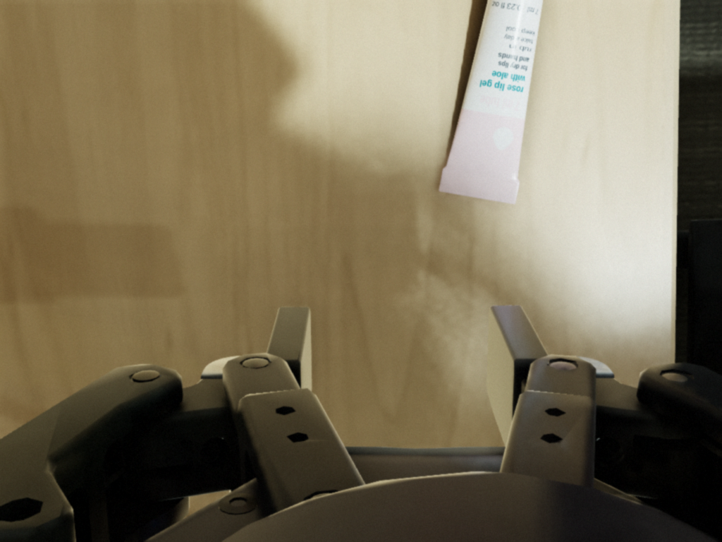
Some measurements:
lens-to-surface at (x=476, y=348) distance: 0.27 m
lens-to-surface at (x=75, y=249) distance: 0.27 m
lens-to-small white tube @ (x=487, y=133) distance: 0.26 m
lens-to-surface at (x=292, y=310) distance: 0.19 m
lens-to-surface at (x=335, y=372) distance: 0.27 m
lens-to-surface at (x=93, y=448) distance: 0.13 m
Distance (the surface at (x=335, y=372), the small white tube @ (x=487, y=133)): 0.09 m
